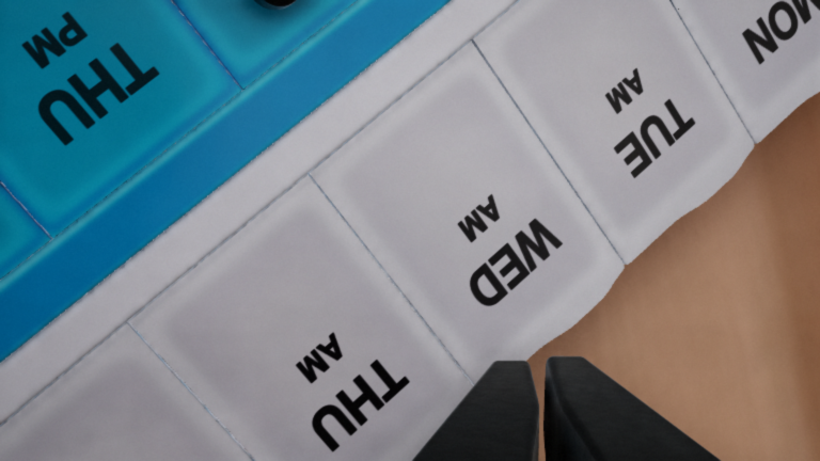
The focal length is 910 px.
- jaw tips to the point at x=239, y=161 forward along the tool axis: 0.3 inches
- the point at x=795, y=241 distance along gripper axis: 2.2 inches
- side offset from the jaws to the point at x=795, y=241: Right 1.9 inches
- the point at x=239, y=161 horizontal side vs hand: Left
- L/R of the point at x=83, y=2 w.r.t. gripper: Left
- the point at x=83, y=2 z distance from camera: 3.8 inches
